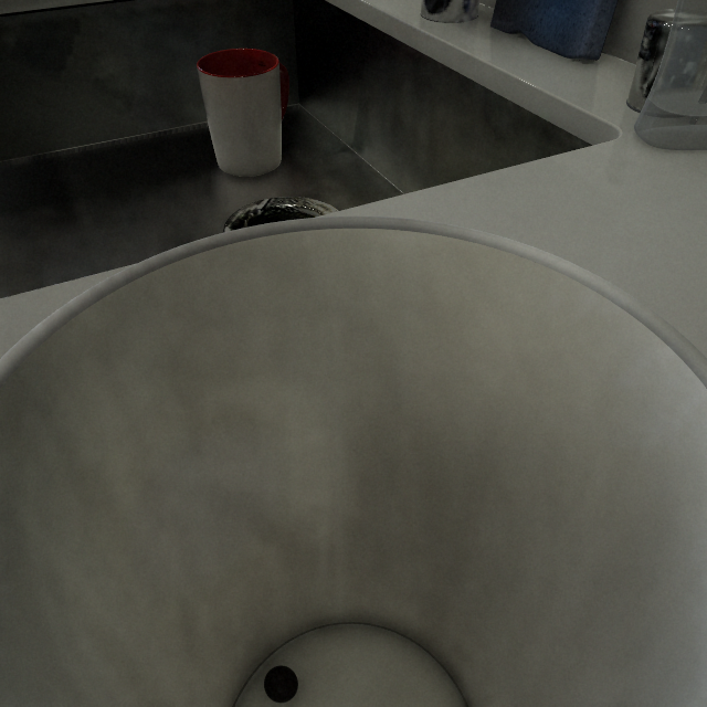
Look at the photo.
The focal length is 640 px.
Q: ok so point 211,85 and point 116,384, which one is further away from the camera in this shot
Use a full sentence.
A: Measured from the camera, the farther of point 211,85 and point 116,384 is point 211,85.
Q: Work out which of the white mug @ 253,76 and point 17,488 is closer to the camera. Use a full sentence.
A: The white mug @ 253,76 and point 17,488 differ in depth, and the closer of them is point 17,488.
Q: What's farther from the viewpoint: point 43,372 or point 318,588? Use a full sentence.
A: Seen from the camera, of point 43,372 and point 318,588 the further one is point 318,588.
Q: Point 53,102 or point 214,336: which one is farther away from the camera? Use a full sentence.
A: Given point 53,102 and point 214,336, the farther one from the lens is point 53,102.
